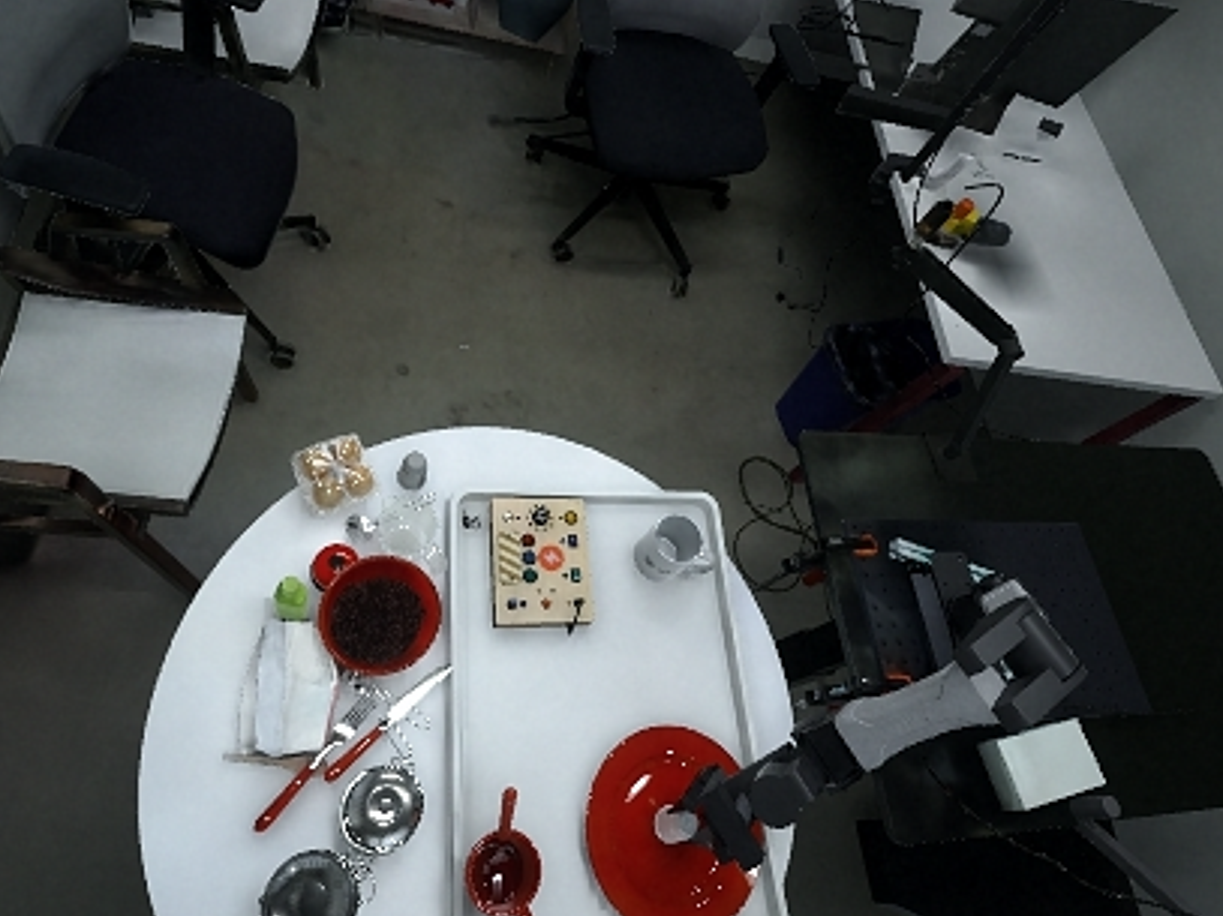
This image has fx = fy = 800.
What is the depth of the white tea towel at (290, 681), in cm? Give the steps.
Actual span ≈ 16.3 cm
Edges: (283, 753), (297, 622)
Apparent span = √((297 − 283)² + (753 − 622)²) = 132 px
Depth = focal length × actual span / apparent span = 800 × 16.3 / 132 = 98.8 cm
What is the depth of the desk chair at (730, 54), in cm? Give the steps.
Actual span ≈ 70.5 cm
Edges: (577, 2), (820, 85)
Apparent span = √((820 − 577)² + (85 − 2)²) = 257 px
Depth = focal length × actual span / apparent span = 800 × 70.5 / 257 = 219.5 cm
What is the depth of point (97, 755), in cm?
158.1
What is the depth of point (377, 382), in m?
2.137
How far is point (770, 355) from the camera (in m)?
2.555
